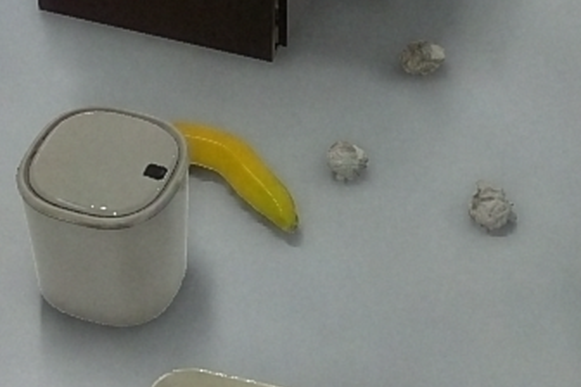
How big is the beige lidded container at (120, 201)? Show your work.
Actual size ≈ 18.2 cm
Edge pixels: (97, 322), (105, 105)
Size in the image = sqrt((105 - 97)^2 + (322 - 105)^2) = 217 px
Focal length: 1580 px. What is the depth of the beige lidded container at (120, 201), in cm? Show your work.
Depth = focal length * actual size / size in the image = 1580 * 18.2 / 217 = 132.5 cm
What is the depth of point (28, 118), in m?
1.533
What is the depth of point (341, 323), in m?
1.327
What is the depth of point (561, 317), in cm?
132.8
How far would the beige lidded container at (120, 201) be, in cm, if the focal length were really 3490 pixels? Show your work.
Depth = focal length * actual size / size in the image = 3490 * 18.2 / 217 = 292.7 cm
